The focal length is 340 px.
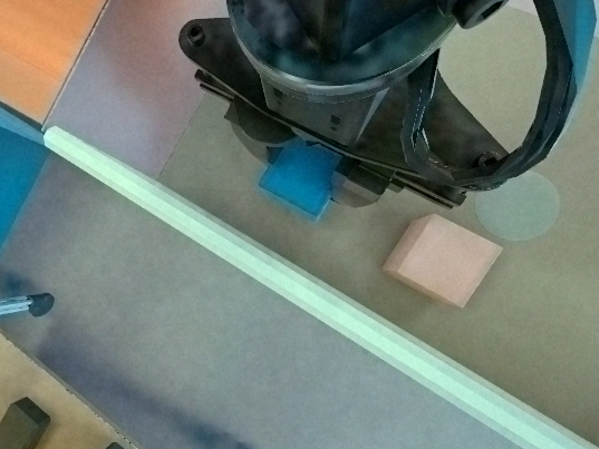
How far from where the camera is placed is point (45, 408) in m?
0.430

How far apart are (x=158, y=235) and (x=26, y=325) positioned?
370 millimetres

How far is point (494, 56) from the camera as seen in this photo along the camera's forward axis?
20.3cm

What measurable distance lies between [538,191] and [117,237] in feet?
2.146

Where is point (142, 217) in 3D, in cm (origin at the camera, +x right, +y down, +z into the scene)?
(-32.8, -1.1, 63.8)

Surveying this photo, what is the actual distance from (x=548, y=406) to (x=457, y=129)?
0.152 m

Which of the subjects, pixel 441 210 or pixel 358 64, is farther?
pixel 441 210

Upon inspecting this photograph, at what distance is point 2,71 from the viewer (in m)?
0.105

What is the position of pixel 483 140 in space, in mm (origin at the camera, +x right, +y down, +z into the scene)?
(43, -20, 105)

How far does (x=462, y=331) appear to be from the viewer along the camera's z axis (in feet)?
0.618

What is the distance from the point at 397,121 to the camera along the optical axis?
0.346 feet

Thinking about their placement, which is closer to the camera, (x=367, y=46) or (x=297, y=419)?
(x=367, y=46)

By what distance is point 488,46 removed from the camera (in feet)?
0.669

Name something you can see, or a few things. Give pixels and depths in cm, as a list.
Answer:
- wooden cube [438,270]: 16.1 cm

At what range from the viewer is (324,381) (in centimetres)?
61.2

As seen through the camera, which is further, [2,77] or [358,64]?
[2,77]

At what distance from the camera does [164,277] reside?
2.052 ft

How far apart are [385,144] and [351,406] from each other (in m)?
0.610
